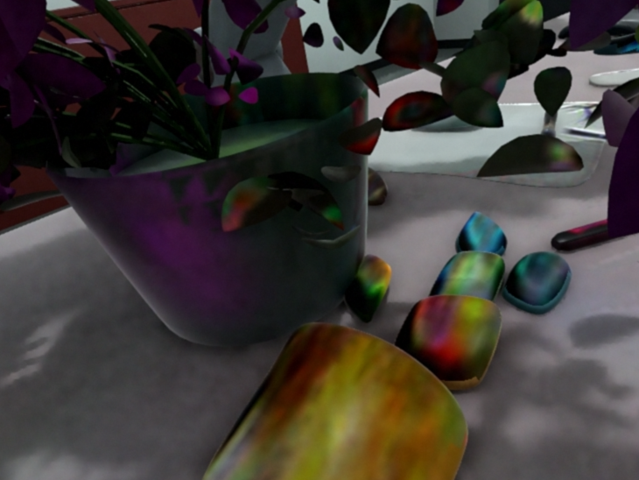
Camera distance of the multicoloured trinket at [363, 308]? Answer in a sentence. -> The estimated depth of the multicoloured trinket at [363, 308] from the camera is 21.1 centimeters.
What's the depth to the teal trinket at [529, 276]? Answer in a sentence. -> The scene depth at the teal trinket at [529, 276] is 20.9 centimeters.
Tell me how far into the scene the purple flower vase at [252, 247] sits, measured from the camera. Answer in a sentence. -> Measured from the camera, the purple flower vase at [252, 247] is 17.2 centimeters away.
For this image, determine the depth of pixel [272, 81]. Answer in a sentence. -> The scene depth at pixel [272, 81] is 28.2 centimeters.
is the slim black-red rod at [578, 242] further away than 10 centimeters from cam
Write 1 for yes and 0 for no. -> 1
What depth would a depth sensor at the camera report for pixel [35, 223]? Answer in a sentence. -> Pixel [35, 223] has a depth from the camera of 41.7 centimeters.
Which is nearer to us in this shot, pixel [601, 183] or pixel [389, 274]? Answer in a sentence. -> Of pixel [601, 183] and pixel [389, 274], the lower depth value goes to pixel [389, 274].
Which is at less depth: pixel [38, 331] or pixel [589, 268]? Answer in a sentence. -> Out of pixel [38, 331] and pixel [589, 268], closest to the camera is pixel [589, 268].
